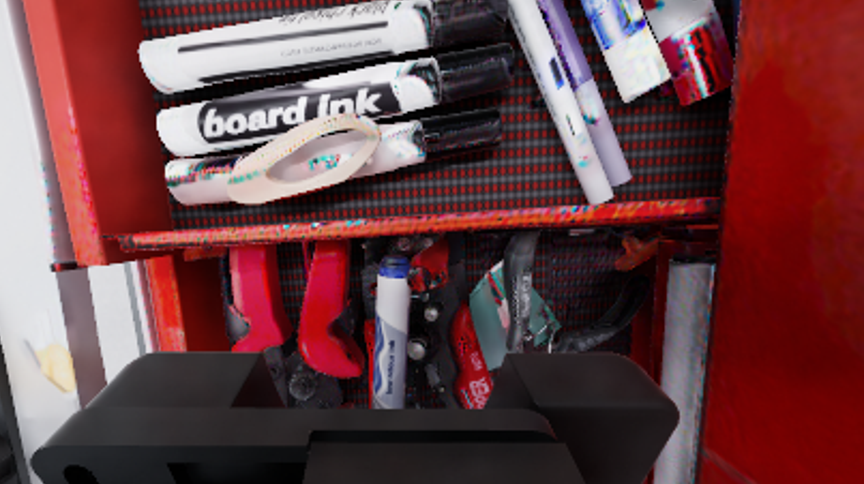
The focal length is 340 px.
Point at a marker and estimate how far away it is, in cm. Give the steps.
Pixel: (251, 50)
Opposite edges: (143, 68), (507, 7)
Apparent size = √((507 − 143)² + (68 − 7)²) = 369 px
Real size ≈ 11.2 cm
Depth = focal length × real size / apparent size = 340 × 11.2 / 369 = 10.3 cm
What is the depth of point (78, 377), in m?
0.192
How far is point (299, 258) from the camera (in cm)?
17.4
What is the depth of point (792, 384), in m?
0.077
